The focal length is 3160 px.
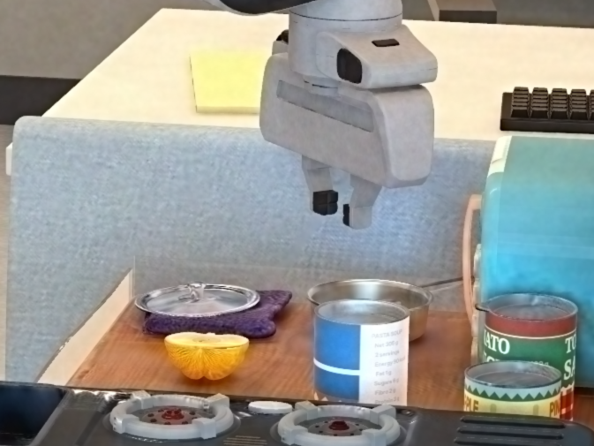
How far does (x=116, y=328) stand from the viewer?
8.076 ft

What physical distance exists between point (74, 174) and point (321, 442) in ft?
2.18

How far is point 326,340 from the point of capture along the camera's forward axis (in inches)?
86.89

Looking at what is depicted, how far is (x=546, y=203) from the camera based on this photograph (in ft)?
7.50

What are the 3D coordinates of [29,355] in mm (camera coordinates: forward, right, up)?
(2675, -226, -112)

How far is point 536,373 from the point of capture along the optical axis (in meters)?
2.20

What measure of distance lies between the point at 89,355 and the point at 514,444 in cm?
44.9

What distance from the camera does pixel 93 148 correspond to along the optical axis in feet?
8.70

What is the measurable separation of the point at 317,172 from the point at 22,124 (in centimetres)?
29.7

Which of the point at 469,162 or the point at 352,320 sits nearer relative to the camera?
the point at 352,320

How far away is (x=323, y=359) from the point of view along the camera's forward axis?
7.259 feet

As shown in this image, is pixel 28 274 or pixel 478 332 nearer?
pixel 478 332

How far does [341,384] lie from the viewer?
220.6 centimetres

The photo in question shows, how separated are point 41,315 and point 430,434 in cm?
66.5

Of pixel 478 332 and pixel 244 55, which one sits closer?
pixel 478 332

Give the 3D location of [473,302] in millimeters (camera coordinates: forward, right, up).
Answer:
(2308, 129, -58)

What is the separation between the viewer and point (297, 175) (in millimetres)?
2626
